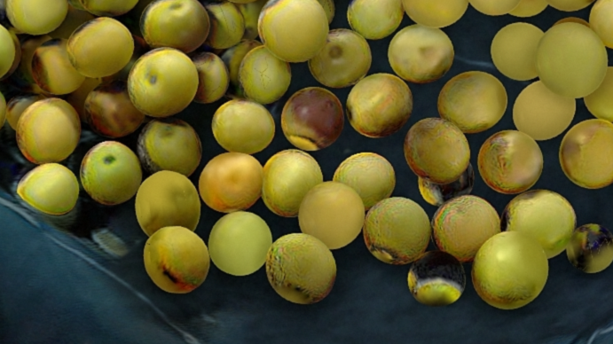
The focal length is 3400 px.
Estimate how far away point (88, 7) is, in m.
1.70
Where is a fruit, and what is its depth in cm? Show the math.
Pixel: (410, 233)
Edges: (362, 230), (431, 230)
Span in pixels = 431 − 362 = 69 px
Physical span ≈ 3.3 cm
Depth = focal length × physical span / span in pixels = 3400 × 3.3 / 69 = 162.6 cm
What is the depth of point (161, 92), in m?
1.67
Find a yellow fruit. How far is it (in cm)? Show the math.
Pixel: (338, 223)
Edges: (304, 196), (361, 230)
Span in pixels = √((361 − 304)² + (230 − 196)²) = 66 px
Physical span ≈ 3.2 cm
Depth = focal length × physical span / span in pixels = 3400 × 3.2 / 66 = 164.8 cm
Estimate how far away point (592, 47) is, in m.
1.67
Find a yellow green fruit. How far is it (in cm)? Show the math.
Pixel: (577, 52)
Edges: (544, 33), (597, 86)
Span in pixels = √((597 − 544)² + (86 − 33)²) = 75 px
Physical span ≈ 3.7 cm
Depth = focal length × physical span / span in pixels = 3400 × 3.7 / 75 = 167.7 cm
